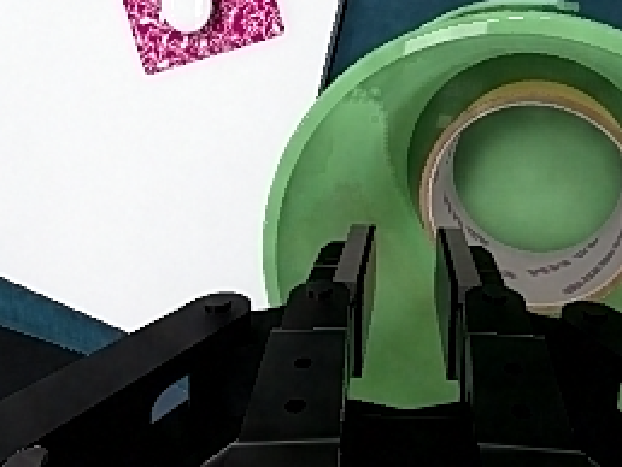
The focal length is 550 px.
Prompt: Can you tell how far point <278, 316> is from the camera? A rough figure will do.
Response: About 0.12 m.

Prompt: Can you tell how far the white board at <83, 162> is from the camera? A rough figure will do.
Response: About 0.35 m.

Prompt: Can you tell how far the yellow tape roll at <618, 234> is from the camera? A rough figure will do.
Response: About 0.21 m.

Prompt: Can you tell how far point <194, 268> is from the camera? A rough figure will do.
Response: About 0.34 m.

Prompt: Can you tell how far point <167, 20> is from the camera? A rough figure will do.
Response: About 0.28 m.

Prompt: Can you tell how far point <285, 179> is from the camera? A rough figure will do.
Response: About 0.16 m.

